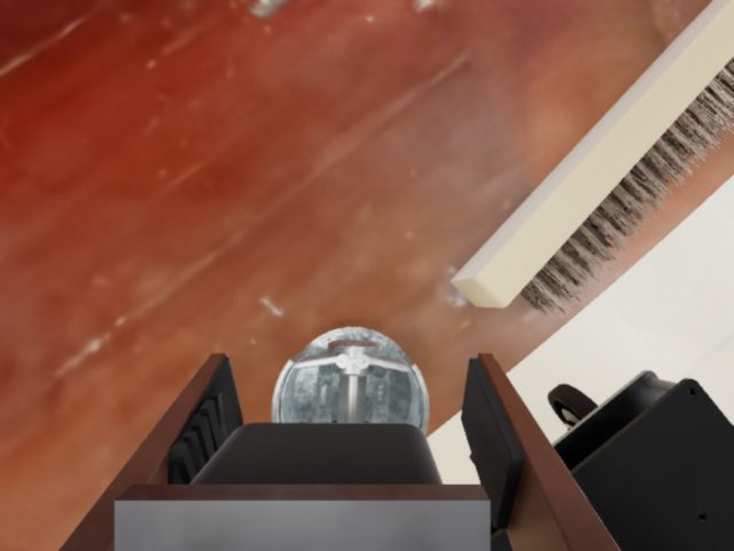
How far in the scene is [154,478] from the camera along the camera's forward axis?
7.4 centimetres

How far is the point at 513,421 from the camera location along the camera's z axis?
0.282 feet

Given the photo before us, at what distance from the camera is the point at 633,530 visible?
1.898 feet

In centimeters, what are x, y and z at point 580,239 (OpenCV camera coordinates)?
(8.2, -1.4, 13.9)

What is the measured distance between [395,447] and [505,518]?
0.070 metres

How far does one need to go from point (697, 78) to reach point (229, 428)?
0.669 feet

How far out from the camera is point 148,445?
0.080m

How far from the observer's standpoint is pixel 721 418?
0.599m

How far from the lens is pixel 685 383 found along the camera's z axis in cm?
60.4

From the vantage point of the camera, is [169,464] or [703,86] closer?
[169,464]

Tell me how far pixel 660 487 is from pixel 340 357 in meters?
0.743

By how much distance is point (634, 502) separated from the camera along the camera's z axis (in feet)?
1.914

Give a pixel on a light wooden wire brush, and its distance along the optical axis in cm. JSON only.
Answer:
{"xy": [709, 55], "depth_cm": 13.5}

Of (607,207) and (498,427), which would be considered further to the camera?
(607,207)

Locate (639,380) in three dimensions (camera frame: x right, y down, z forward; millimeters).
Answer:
(523, 201, 693)

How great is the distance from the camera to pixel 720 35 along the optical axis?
13.5cm

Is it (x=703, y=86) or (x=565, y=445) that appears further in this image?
(x=565, y=445)
